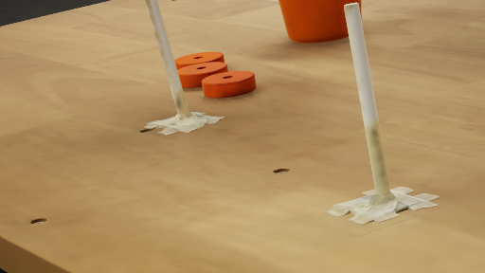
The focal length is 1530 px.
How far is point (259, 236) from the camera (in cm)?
73.3
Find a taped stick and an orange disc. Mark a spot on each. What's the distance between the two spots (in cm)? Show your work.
Taped stick: at (183, 118), depth ≈ 97.4 cm
Orange disc: at (247, 83), depth ≈ 103.0 cm
Gap across the image ≈ 4.7 cm
Depth gap = 103.0 − 97.4 = 5.6 cm
Total distance = √(gap across the image² + depth gap²) = √(4.7² + 5.6²) = 7.3 cm
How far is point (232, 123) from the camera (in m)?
0.958
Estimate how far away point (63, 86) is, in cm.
114.5
